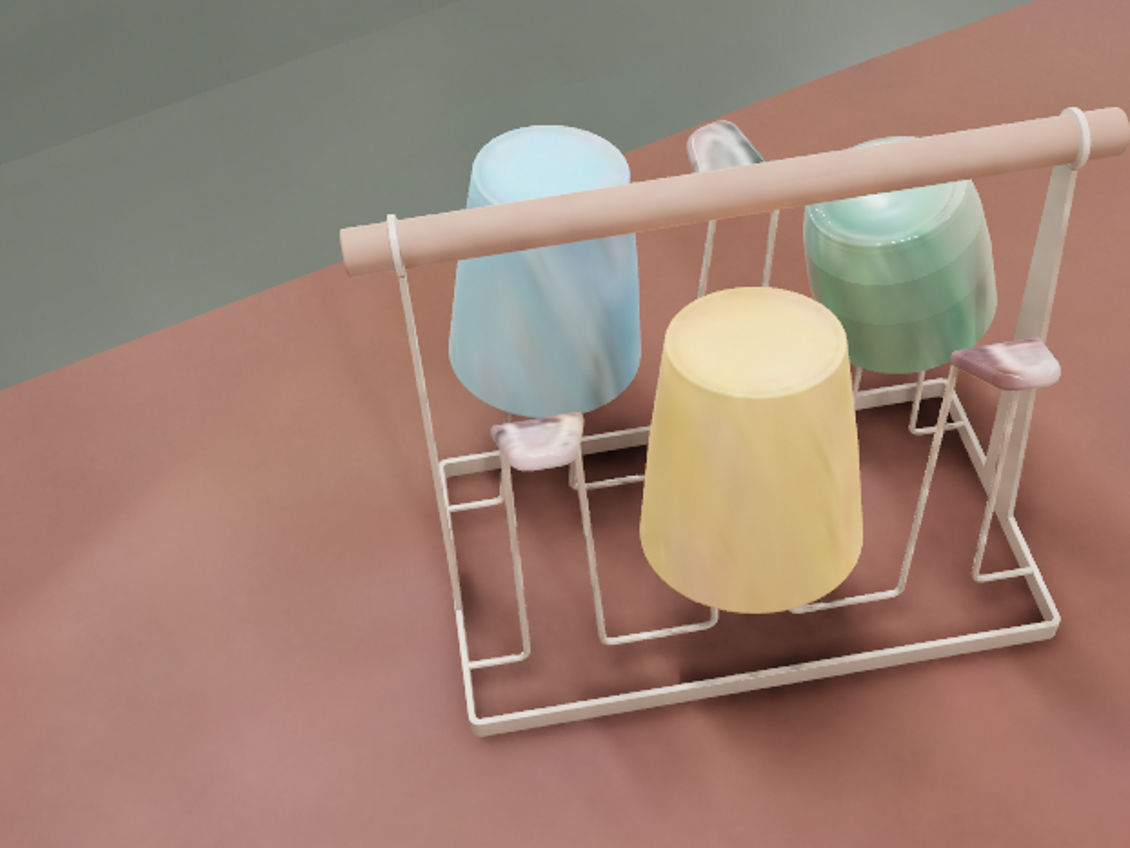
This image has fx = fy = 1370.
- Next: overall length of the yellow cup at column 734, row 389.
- 10.4cm.
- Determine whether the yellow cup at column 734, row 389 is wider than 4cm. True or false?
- True.
